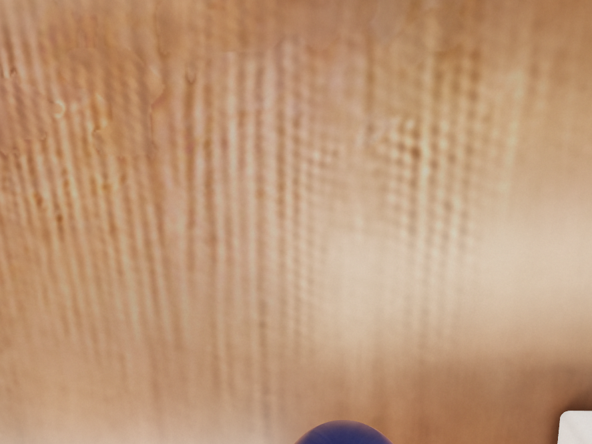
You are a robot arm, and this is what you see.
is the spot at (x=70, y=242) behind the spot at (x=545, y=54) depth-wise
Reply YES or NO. YES
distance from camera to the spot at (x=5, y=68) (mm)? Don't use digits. one hundred fifty-eight millimetres
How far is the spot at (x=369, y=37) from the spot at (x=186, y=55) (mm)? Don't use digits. forty-nine millimetres
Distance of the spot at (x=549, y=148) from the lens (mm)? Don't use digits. one hundred fifty-five millimetres
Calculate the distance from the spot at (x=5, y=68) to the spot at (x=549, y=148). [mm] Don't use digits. one hundred fifty-two millimetres
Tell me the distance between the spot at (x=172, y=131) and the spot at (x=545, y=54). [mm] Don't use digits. one hundred two millimetres
